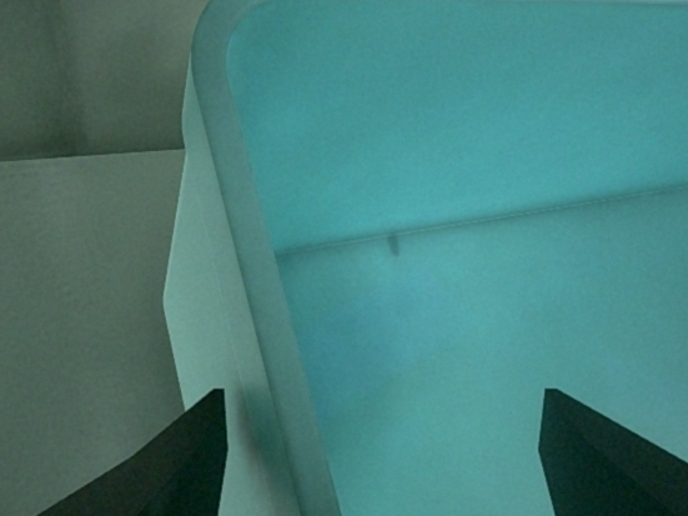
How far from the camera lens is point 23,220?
193 millimetres

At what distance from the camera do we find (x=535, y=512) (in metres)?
0.179

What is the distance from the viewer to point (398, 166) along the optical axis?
137 millimetres

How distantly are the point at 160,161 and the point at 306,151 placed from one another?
0.378ft

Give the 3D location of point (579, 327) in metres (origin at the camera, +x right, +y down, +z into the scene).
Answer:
(0.073, 0.022, 0.203)

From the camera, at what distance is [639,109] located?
0.482 feet

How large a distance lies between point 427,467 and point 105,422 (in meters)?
0.087

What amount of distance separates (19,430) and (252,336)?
0.134m

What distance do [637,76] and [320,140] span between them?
6.5 centimetres

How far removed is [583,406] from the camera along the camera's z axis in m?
0.080

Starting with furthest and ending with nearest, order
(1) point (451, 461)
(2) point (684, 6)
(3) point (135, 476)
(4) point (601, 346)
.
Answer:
(4) point (601, 346) → (1) point (451, 461) → (2) point (684, 6) → (3) point (135, 476)

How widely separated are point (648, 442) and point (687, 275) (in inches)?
7.14

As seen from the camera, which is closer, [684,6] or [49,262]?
[684,6]

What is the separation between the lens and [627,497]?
0.064 meters

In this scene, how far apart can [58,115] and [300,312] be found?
0.317 ft

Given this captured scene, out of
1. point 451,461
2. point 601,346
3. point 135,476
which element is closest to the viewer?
point 135,476

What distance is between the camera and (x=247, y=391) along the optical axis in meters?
0.072

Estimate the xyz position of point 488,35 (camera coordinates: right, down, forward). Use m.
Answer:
(0.021, -0.033, 0.097)

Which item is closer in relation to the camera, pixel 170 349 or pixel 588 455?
pixel 588 455

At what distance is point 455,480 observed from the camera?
17.3 cm

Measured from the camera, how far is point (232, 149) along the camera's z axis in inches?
2.61

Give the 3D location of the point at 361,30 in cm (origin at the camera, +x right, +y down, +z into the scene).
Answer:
(0.2, -3.0, 8.6)

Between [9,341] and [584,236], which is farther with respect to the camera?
[584,236]
